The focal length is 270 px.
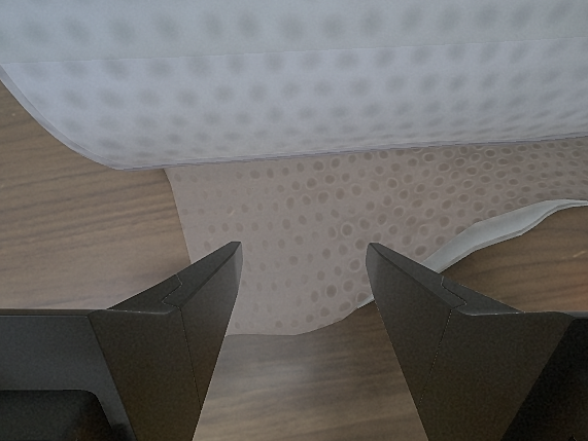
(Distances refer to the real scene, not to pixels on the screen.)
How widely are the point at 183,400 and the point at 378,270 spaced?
0.071m

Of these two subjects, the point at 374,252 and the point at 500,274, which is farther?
the point at 500,274

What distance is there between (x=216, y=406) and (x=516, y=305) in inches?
6.56

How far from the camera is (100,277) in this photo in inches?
5.73

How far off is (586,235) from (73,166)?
306 mm

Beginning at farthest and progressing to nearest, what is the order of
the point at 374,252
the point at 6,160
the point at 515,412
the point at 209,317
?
the point at 6,160 > the point at 374,252 > the point at 209,317 > the point at 515,412

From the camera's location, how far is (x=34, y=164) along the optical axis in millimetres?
162

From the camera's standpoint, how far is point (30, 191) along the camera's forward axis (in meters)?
0.158

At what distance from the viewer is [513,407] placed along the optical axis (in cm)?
4.6

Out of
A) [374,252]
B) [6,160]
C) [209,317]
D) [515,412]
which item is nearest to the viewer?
[515,412]

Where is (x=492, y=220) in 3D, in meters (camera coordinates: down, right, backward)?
(0.001, 0.110, -0.148)

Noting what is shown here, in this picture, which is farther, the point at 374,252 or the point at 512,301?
the point at 512,301

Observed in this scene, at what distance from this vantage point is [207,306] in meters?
0.074

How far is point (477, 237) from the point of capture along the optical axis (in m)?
0.142

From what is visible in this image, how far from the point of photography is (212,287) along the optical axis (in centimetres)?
7.7

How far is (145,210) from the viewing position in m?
0.156

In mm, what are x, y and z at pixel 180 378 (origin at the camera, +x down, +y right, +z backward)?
(37, -26, -61)

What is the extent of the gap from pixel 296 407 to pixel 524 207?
165mm

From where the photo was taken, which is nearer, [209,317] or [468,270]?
[209,317]

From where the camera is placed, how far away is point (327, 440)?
12.7 cm

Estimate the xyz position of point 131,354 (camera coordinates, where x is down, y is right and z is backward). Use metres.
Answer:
(0.022, -0.027, -0.044)

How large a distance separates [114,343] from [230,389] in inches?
4.44

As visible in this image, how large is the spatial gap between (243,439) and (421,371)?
0.103 metres
